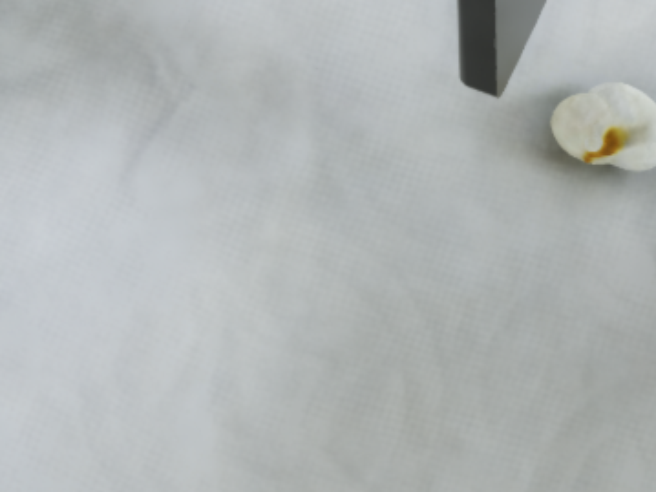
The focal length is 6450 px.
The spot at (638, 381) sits 0.991 m from the camera.
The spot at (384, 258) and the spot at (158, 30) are 0.050 m apart.
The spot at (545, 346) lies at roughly 0.994 m from the camera.
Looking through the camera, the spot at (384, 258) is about 1.001 m away.
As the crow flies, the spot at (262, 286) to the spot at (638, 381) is 0.060 m.
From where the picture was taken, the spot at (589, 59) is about 1.014 m away.
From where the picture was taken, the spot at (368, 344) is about 0.995 m away.
